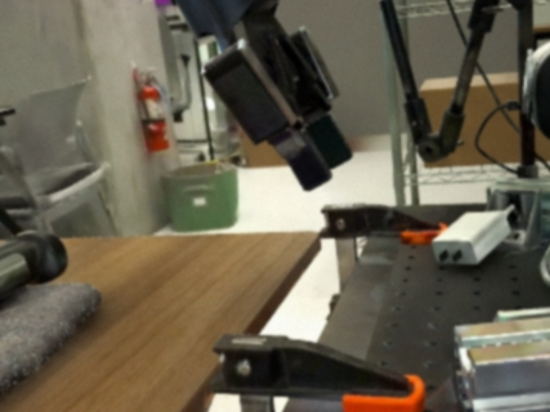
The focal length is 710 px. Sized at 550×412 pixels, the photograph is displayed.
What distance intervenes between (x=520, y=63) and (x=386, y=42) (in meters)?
0.987

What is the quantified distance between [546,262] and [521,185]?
98mm

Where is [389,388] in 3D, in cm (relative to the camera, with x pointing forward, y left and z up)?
(33.8, -5.5, -8.8)

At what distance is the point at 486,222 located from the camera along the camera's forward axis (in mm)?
513

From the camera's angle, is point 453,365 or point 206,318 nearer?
point 453,365

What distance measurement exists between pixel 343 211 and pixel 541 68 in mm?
194

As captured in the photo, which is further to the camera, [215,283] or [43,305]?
[215,283]

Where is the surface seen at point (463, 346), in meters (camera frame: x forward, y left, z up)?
(0.320, -0.086, -0.064)

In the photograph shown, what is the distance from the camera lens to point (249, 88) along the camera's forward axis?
43.3 centimetres

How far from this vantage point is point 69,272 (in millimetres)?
681

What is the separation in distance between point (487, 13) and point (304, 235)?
0.934 ft

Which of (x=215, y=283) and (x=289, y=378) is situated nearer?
(x=289, y=378)

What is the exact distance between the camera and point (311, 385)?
352 millimetres

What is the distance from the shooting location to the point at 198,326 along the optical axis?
0.516 meters

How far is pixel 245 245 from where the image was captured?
0.697 metres

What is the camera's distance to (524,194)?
55.5 cm

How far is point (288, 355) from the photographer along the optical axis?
35.2cm
